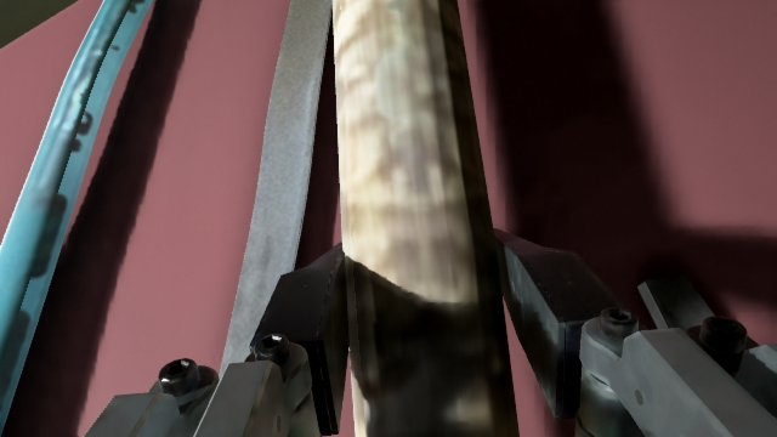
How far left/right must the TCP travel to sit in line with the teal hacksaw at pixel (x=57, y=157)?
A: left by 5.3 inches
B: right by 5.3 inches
A
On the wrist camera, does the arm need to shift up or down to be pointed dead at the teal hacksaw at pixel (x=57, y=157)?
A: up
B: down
A
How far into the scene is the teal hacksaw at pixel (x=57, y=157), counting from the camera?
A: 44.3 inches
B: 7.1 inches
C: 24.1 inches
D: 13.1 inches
B
